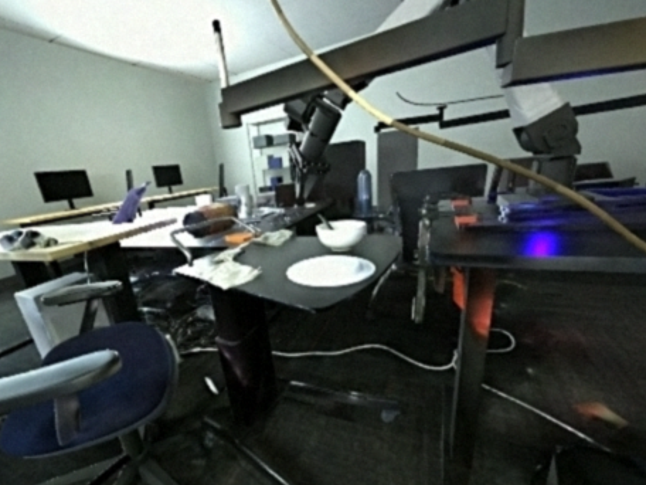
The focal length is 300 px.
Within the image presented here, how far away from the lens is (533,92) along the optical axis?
1.988ft

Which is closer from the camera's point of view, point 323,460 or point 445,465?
point 445,465

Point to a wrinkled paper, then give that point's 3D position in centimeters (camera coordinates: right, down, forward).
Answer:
(231, 274), at (-22.6, 8.2, 65.8)

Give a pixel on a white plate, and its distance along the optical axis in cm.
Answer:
[347,270], 61.7 cm

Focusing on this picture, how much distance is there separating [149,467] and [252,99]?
1015 mm

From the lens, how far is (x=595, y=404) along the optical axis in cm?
115.7

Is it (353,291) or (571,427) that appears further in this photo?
(571,427)

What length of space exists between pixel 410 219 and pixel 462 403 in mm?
1667

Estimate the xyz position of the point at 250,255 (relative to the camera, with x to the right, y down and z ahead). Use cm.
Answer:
(-22.5, 4.8, 82.3)

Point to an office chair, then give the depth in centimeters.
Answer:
[91,380], 42.0 centimeters

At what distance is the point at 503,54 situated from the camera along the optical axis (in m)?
0.225

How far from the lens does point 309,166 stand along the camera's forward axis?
0.710m

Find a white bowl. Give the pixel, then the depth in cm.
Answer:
(342, 236), 75.8 cm

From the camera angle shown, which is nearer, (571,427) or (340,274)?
(340,274)

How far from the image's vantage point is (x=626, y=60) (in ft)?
0.709

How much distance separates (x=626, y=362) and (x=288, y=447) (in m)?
1.453

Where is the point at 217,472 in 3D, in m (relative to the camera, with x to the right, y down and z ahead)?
(-0.359, 0.767, 0.849)

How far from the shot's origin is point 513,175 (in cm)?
213.7

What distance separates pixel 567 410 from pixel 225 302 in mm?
1260

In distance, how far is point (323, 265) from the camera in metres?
0.653

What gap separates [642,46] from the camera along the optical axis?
0.214m
